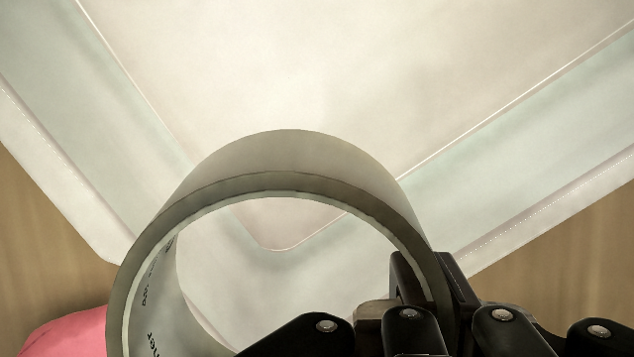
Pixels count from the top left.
**Question:** Guess how far pixel (307, 50) is from the lens.
**Answer:** Looking through the camera, pixel (307, 50) is about 31.9 cm away.

**Question:** Relative to the camera, is pixel (371, 271) nearer than the grey tape roll at pixel (334, 169)?
**Answer:** No

**Question:** Identify the one closer to the camera: pixel (104, 53) or pixel (323, 180).
**Answer:** Between pixel (104, 53) and pixel (323, 180), the one closer to the camera is pixel (323, 180).

**Question:** How far into the scene is pixel (275, 335), counting from the camera?
**Answer:** The z-distance from the camera to pixel (275, 335) is 11.4 cm.

